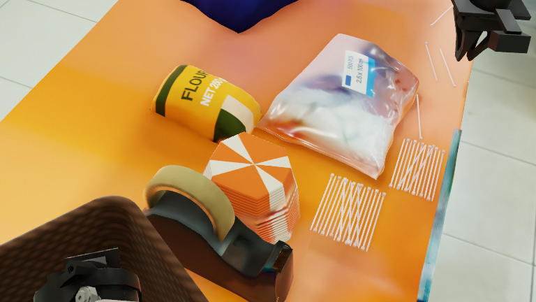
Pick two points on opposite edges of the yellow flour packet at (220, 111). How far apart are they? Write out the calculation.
Real size ≈ 14.5 cm
Endpoints: (162, 82), (253, 128)
Size in pixels = √((253 - 162)² + (128 - 82)²) = 102 px
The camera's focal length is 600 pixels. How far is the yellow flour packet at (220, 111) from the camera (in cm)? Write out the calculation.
Depth = focal length · real size / size in pixels = 600 · 14.5 / 102 = 85.3 cm
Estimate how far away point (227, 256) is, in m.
0.641
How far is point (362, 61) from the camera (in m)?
0.889
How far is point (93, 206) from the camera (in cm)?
57.1
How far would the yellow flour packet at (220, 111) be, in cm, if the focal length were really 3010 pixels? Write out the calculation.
Depth = focal length · real size / size in pixels = 3010 · 14.5 / 102 = 427.9 cm
